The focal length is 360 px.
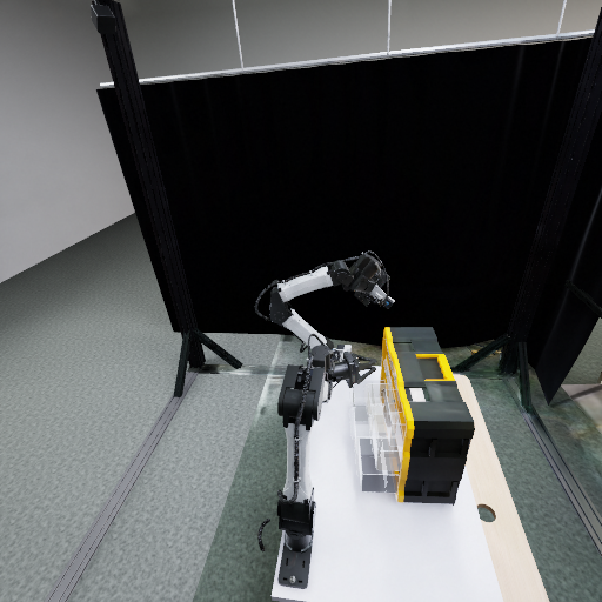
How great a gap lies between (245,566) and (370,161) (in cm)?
195.4

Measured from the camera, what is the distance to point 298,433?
793 millimetres

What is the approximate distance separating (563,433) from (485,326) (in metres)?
0.783

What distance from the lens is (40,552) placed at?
145.6cm

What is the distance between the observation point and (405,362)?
98.8 centimetres

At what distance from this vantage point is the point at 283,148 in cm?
198.1

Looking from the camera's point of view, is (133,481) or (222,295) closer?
(133,481)

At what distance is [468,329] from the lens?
93.71 inches

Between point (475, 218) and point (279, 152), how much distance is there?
1.149 meters

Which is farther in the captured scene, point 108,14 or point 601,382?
point 601,382

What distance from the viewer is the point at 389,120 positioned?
71.16 inches

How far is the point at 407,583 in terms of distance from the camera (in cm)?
81.3

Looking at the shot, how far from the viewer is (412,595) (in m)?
0.794

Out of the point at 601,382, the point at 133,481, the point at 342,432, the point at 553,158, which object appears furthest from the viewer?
the point at 601,382

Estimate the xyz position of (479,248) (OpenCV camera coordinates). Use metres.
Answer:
(1.029, -0.302, 2.077)

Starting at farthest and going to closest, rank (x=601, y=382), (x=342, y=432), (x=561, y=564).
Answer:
1. (x=601, y=382)
2. (x=561, y=564)
3. (x=342, y=432)

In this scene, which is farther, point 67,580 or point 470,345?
point 470,345

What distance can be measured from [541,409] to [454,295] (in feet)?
2.520

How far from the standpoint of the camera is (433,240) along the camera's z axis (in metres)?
2.088

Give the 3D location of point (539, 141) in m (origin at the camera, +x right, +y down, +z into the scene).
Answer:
(1.198, -0.801, 1.809)

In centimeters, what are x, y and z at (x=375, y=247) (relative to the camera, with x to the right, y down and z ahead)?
(45.3, -32.5, 218.3)

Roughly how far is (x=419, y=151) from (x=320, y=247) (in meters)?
0.771

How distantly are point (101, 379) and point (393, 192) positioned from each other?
2167mm
